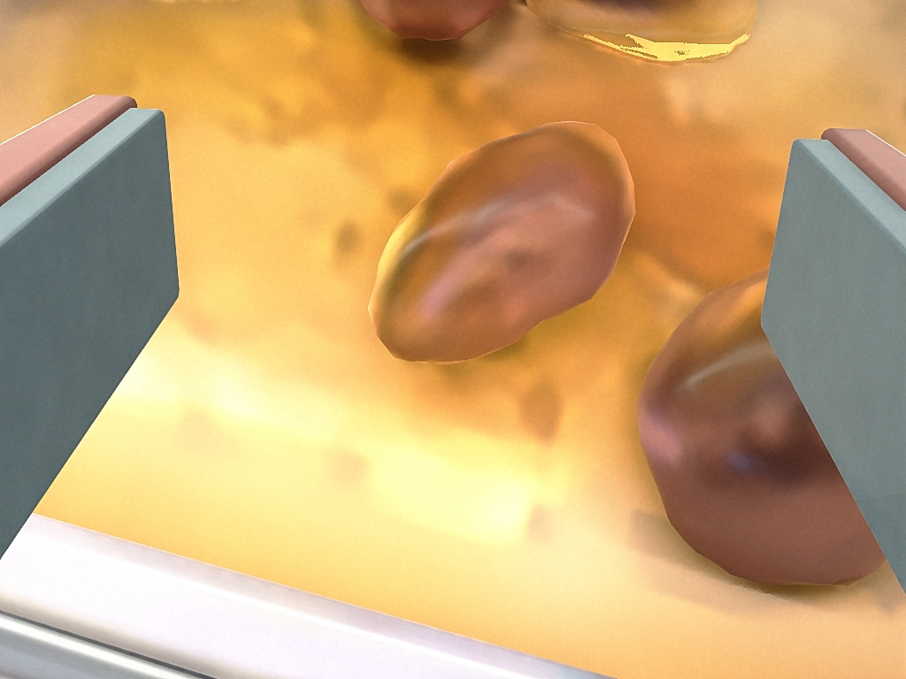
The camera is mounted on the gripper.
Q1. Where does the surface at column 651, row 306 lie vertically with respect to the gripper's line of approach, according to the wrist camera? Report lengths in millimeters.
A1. down: 51

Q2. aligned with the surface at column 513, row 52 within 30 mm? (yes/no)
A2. Yes.

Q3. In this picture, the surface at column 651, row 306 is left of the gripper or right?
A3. right

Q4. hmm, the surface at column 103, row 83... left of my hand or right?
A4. left

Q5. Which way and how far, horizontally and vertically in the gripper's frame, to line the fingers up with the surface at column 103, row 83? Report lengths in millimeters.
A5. left: 83 / down: 15

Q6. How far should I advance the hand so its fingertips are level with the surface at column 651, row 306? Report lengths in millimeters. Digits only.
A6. 90

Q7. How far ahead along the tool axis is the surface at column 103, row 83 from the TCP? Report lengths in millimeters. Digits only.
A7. 125

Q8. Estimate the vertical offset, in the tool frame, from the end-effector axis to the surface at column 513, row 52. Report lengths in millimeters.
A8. down: 11

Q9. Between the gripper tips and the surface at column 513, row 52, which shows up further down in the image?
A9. The gripper tips.

